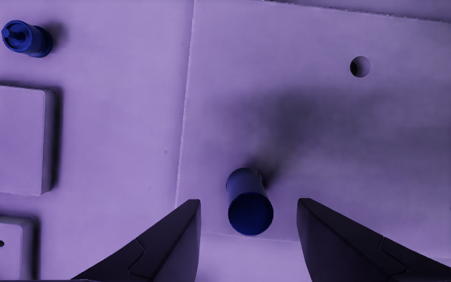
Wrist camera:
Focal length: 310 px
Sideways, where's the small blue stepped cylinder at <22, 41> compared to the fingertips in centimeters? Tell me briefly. That's 9.6 centimeters to the left.
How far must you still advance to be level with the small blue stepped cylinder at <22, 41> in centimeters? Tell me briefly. 4.5 centimeters or so.
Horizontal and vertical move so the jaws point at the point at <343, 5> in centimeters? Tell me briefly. Slide 4.7 centimeters to the right and 7.4 centimeters up.
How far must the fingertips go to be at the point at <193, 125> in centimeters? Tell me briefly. I'd put it at 4.9 centimeters.
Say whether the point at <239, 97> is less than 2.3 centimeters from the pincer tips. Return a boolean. false
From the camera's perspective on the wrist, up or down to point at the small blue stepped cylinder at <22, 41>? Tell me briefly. Up, toward the small blue stepped cylinder at <22, 41>.
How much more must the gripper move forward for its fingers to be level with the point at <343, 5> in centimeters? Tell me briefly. About 6.1 centimeters along the axis.
